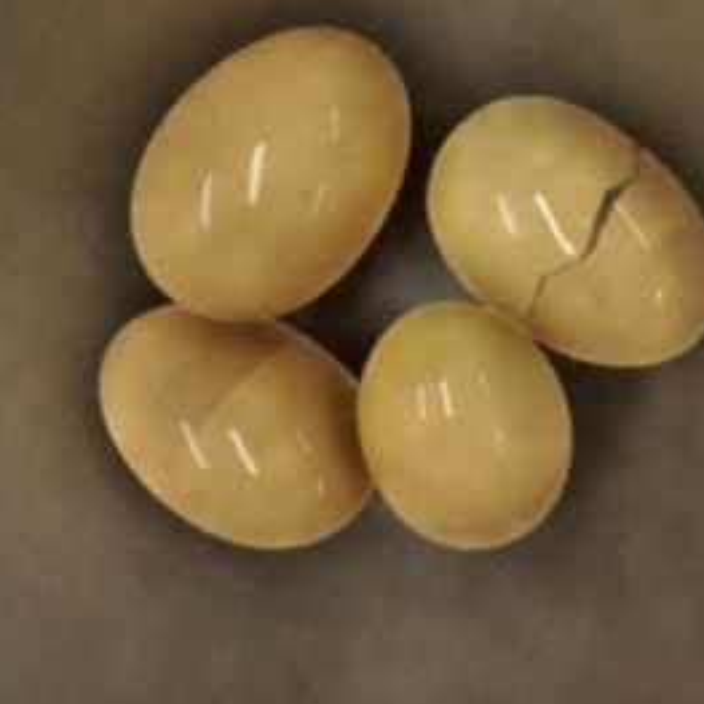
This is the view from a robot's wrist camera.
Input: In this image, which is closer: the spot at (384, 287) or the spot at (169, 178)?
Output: spot at (169, 178)
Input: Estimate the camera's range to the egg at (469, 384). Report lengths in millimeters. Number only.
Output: 112
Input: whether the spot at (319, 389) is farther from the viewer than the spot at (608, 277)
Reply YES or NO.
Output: YES
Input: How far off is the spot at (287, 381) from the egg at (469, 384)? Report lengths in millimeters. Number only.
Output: 39
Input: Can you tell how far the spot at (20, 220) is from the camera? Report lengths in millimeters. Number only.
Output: 139
